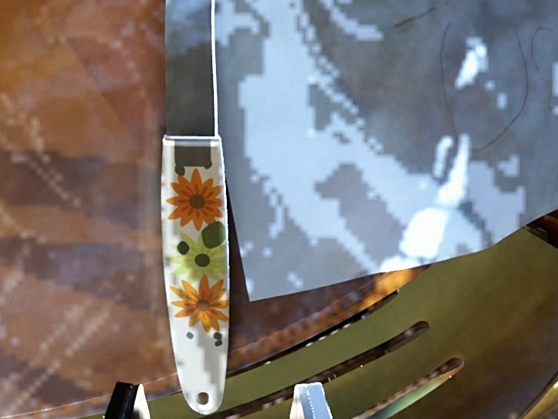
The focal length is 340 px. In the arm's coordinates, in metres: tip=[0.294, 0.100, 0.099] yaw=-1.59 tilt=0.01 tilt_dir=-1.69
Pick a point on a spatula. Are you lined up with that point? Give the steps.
Spatula: at (194, 318)
Going straight down, the gripper lands at: (220, 330)
Error right in the image ≈ -0.009 m
Error up in the image ≈ 0.006 m
Image right, in the arm's axes = (cos(yaw), sin(yaw)) = (cos(-1.59), sin(-1.59)) = (-0.019, -1.000)
Image up, in the arm's axes = (-sin(yaw), cos(yaw)) = (1.000, -0.019)
Move = error right · image right + error up · image up = -0.009 · (-0.019, -1.000) + 0.006 · (1.000, -0.019) = (0.006, 0.009) m
Target = tip + move = (0.294, 0.100) + (0.006, 0.009) = (0.300, 0.109) m
Length of the move = √(0.006² + 0.009²) = 0.011 m
Lined up (within 0.02 m)? 0.011 < 0.02, so yes
